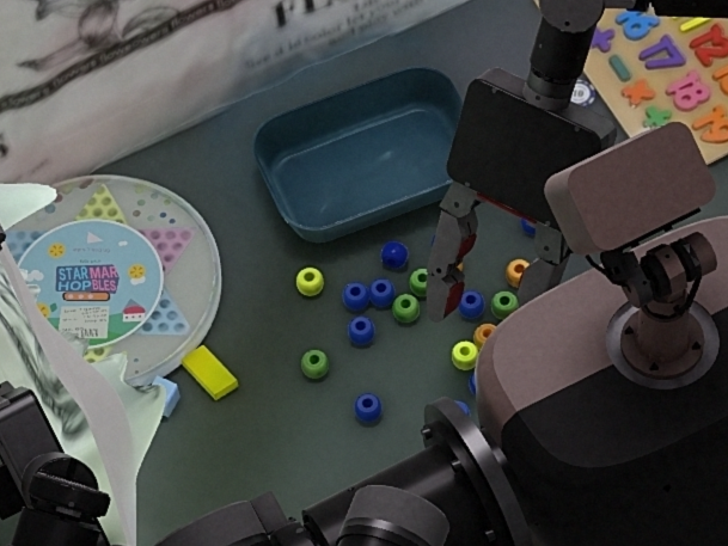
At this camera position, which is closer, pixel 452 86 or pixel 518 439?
pixel 518 439

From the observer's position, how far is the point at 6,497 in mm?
2199

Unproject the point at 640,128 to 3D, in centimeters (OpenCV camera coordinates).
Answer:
(30.2, -15.8, 293.6)

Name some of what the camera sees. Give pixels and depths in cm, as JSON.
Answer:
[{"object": "yellow block", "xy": [219, 374], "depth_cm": 279.9}, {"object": "blue storage box", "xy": [381, 159], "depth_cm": 294.1}]

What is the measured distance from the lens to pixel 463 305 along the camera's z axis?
9.241ft

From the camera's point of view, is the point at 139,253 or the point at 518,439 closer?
the point at 518,439

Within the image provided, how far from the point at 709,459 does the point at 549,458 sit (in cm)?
13.5

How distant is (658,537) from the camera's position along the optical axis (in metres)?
2.233

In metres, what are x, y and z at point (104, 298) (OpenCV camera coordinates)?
(-0.275, 0.027, 2.843)

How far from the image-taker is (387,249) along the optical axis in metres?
2.851

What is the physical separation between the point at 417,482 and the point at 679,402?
0.222 metres

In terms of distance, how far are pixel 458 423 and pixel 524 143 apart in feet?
1.505

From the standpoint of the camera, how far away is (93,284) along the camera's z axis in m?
2.852

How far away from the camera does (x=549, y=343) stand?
7.141 feet

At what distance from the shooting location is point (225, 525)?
2.153 m

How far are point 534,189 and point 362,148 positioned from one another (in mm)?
427

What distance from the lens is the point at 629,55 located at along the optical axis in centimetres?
298.9
